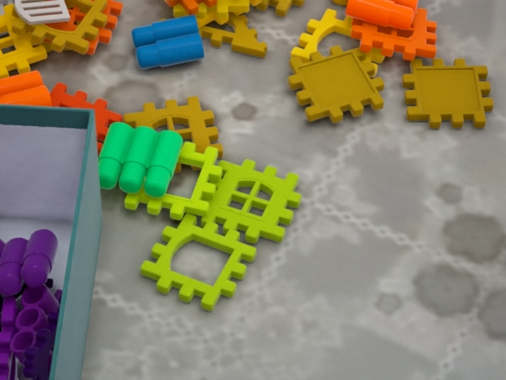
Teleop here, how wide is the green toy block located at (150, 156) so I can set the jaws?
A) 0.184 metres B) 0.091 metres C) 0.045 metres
C
